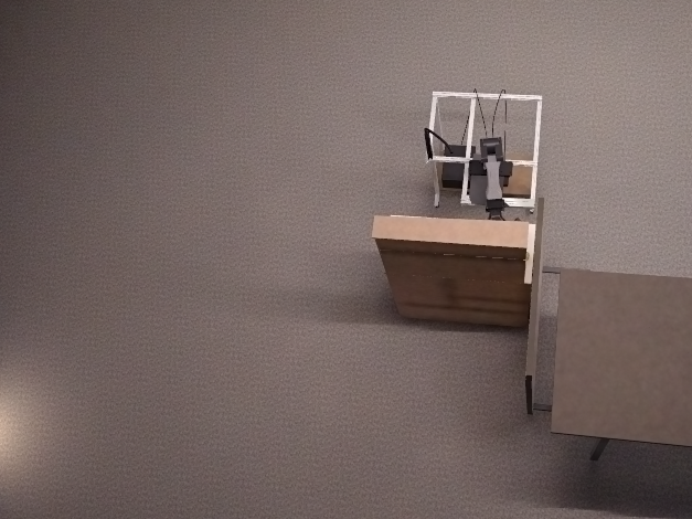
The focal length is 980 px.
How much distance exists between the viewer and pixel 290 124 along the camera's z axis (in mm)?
5513

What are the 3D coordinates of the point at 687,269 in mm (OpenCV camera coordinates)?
(1704, 52, 4889)

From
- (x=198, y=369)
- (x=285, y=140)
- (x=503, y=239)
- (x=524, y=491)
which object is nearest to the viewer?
(x=503, y=239)

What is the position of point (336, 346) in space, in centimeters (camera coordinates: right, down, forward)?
(-5.1, 44.5, 502.4)

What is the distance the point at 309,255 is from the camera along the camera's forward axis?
17.125 feet

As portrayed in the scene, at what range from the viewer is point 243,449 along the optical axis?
4.909m

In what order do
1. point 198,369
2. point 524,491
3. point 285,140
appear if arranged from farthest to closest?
point 285,140 > point 198,369 > point 524,491

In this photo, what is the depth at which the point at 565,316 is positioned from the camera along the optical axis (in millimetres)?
4206

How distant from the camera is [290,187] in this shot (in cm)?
537.7

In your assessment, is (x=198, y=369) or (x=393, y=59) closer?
(x=198, y=369)

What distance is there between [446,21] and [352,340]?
194.4cm

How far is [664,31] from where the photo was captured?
5.364m

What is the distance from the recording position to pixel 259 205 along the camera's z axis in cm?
536.5

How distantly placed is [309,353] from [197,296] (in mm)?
705

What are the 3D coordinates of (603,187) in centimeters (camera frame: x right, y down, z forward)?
(134.2, -37.7, 510.6)

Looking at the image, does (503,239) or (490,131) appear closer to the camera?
(503,239)

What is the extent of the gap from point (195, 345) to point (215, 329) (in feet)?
0.430

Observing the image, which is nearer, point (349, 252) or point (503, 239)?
point (503, 239)

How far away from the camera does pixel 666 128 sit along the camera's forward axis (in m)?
5.166

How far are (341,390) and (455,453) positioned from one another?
25.52 inches

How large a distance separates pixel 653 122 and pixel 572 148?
451 millimetres

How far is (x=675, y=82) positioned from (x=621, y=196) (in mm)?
730

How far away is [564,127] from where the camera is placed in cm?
525.6
